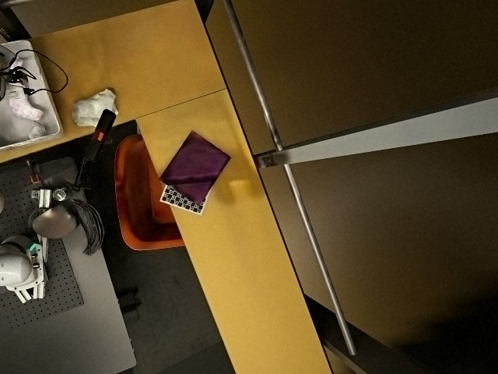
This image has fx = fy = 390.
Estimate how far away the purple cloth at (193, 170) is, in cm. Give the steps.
Real size ≈ 28.2 cm
Opposite edges: (179, 192), (211, 143)
Size in the image = √((211 - 179)² + (192 - 143)²) = 59 px
Depth = focal length × real size / size in the image = 390 × 28.2 / 59 = 186.4 cm
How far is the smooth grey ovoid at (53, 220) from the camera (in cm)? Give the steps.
Real size ≈ 12.7 cm
Opposite edges: (51, 208), (56, 238)
Size in the image = √((56 - 51)² + (238 - 208)²) = 30 px
Depth = focal length × real size / size in the image = 390 × 12.7 / 30 = 165.1 cm
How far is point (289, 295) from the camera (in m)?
2.013
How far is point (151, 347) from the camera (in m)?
2.552
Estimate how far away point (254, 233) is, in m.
1.961
